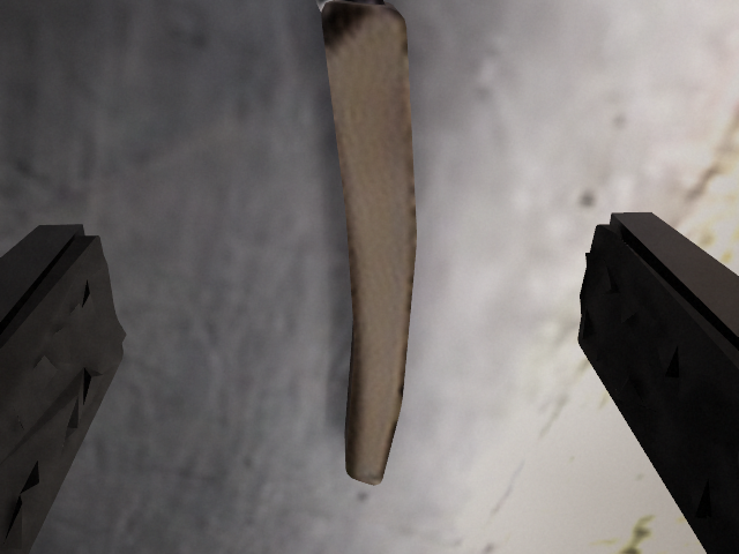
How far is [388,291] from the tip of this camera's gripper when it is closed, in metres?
0.030

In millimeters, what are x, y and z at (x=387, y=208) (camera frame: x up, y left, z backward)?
(10, -3, -96)

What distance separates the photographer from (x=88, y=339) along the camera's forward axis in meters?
0.063

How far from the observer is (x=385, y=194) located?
95 millimetres

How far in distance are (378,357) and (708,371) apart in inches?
2.51

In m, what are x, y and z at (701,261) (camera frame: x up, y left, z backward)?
(0.001, -0.030, -0.061)

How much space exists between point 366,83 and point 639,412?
0.053 m

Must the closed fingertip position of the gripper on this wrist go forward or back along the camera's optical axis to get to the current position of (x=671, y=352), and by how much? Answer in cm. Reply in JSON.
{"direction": "back", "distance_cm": 1.8}

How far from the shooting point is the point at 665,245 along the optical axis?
0.064 m

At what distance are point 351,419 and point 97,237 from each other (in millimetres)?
60

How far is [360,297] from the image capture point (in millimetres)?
103

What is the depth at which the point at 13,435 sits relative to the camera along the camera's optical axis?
48 mm

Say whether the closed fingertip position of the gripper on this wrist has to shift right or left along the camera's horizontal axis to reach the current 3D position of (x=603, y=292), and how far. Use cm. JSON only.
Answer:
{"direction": "right", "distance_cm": 2.5}

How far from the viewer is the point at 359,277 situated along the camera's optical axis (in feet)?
0.333

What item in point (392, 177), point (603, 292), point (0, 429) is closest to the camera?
point (0, 429)

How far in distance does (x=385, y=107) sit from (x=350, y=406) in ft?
0.166

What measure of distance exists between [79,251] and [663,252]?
55mm

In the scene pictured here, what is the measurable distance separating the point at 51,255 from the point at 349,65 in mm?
45

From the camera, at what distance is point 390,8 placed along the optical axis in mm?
84

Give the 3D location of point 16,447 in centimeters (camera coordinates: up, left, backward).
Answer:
(-1.2, 2.6, -4.9)

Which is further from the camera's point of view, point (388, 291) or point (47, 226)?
point (388, 291)

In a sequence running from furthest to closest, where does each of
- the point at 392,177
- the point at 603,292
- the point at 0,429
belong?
the point at 392,177 → the point at 603,292 → the point at 0,429

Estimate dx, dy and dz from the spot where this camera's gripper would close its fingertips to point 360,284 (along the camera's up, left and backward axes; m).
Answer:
(0.000, 0.000, -0.029)

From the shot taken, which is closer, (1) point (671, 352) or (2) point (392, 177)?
(1) point (671, 352)

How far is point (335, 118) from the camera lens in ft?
0.295

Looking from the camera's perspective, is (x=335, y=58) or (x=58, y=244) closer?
(x=58, y=244)

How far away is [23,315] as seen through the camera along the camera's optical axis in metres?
0.053
